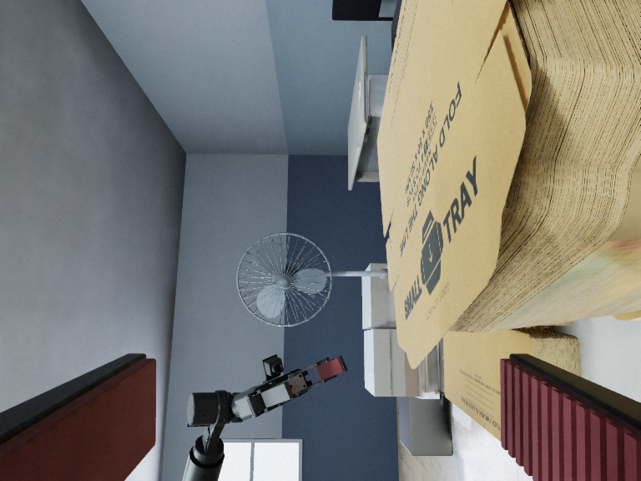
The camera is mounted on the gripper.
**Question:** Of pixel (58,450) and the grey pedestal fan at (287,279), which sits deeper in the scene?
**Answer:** the grey pedestal fan at (287,279)

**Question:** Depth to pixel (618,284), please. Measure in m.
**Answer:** 0.193 metres

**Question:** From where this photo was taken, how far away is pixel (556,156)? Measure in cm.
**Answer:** 14.1 centimetres

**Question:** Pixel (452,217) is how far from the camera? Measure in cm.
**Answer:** 17.9 centimetres

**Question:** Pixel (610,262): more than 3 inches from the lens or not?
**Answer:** yes

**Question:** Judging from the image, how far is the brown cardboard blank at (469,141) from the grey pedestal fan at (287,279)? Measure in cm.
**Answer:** 193.1 centimetres

